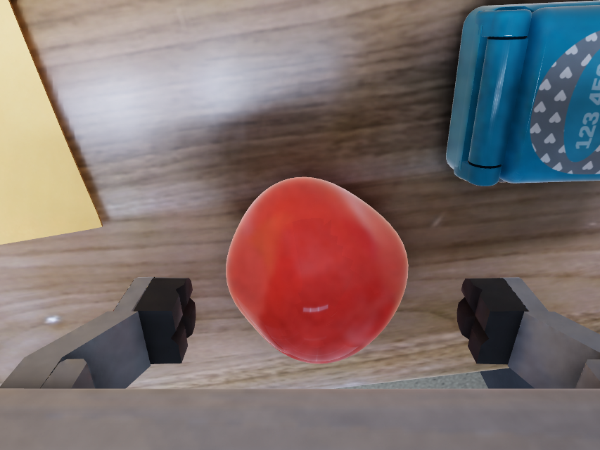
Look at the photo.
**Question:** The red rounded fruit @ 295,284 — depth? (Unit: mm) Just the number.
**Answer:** 107

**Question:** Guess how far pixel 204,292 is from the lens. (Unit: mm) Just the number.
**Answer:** 175

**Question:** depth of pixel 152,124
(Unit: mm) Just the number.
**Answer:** 141

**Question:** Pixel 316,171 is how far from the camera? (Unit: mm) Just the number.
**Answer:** 150

